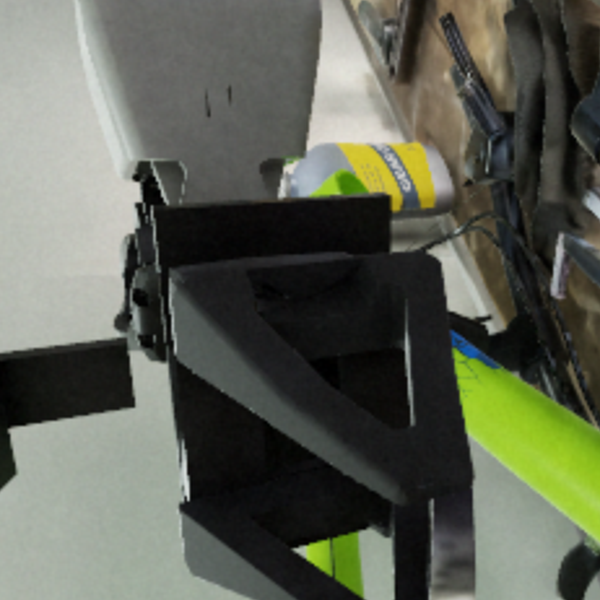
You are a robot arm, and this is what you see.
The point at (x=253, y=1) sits 27.5 centimeters from the camera.
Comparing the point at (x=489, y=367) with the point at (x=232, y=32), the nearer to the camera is the point at (x=232, y=32).
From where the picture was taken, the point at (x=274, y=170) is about 28.6 centimeters away.
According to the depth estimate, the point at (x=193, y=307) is 15.8 centimeters from the camera.
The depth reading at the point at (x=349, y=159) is 76.6 centimeters.
